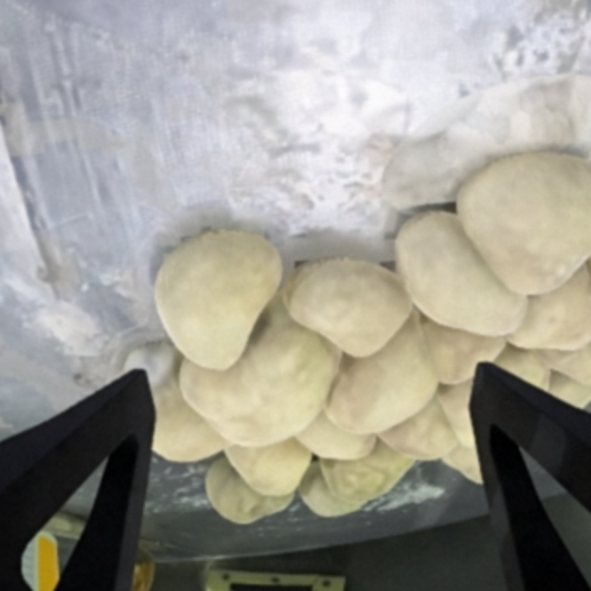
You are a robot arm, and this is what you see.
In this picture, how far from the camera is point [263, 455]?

12.7 inches

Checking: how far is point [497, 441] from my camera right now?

4.1 inches

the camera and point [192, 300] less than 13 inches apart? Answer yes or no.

yes

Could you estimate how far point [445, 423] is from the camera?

12.2 inches

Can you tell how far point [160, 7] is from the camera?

6.5 inches

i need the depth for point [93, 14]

6.4 inches

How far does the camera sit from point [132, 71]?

7.1 inches

